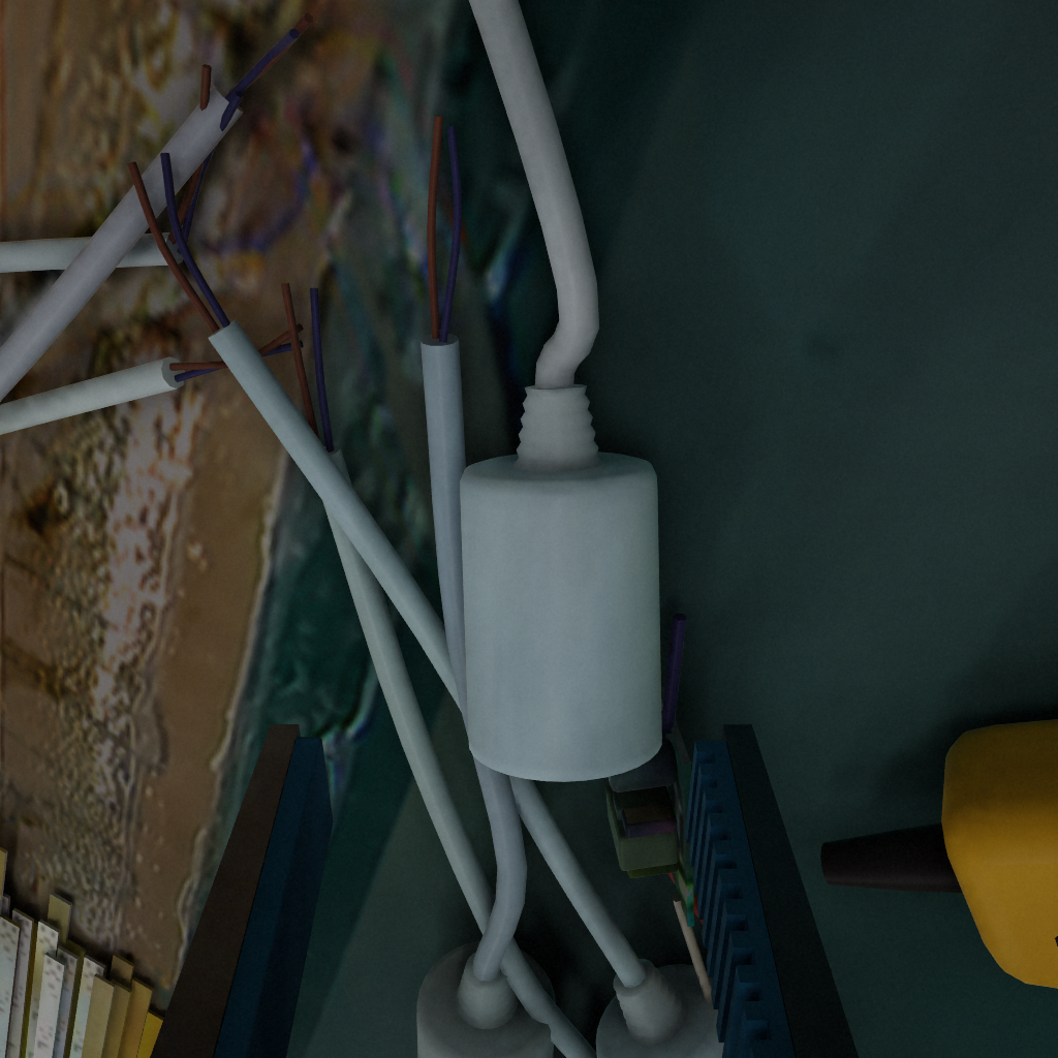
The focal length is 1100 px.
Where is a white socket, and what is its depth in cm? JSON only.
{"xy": [531, 695], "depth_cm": 14.3}
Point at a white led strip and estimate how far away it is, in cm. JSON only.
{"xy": [52, 972], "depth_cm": 29.9}
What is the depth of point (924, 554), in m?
0.153
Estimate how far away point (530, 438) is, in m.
0.145
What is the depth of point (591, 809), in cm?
20.2
